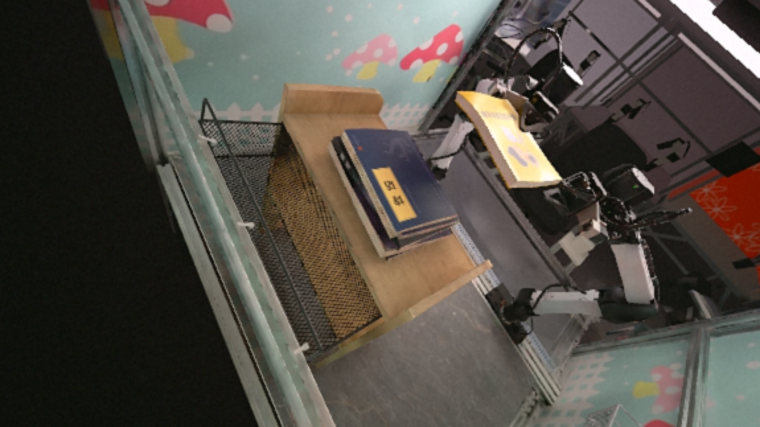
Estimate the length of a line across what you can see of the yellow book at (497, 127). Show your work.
Actual size ~ 21.5 cm
Edge pixels: (472, 91), (537, 186)
Apparent size = sqrt((537 - 472)**2 + (186 - 91)**2) = 115 px
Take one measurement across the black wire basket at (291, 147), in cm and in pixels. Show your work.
Actual size ~ 38.0 cm
Edge pixels: (228, 120), (341, 342)
Apparent size = sqrt((341 - 228)**2 + (342 - 120)**2) = 249 px
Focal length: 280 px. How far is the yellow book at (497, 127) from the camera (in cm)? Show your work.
Distance from the camera = focal length * actual size / apparent size = 280 * 21.5 / 115 = 52.3 cm
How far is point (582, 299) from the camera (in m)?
0.830
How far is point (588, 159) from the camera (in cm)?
216.3
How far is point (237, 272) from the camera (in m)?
0.322
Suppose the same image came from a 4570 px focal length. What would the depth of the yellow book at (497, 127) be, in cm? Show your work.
Distance from the camera = focal length * actual size / apparent size = 4570 * 21.5 / 115 = 854.4 cm
